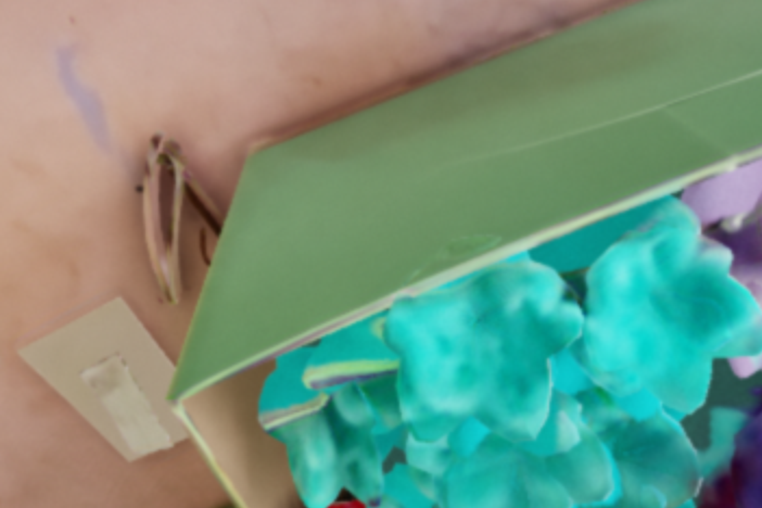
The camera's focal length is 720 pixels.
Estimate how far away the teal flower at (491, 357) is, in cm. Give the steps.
True size ≈ 3.4 cm
Edge pixels: (397, 390), (581, 327)
Size in the image = √((581 − 397)² + (390 − 327)²) = 194 px
Distance from the camera = focal length × true size ÷ size in the image = 720 × 3.4 ÷ 194 = 12.6 cm
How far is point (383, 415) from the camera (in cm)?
16.3
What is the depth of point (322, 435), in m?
0.17
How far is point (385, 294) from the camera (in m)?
0.12
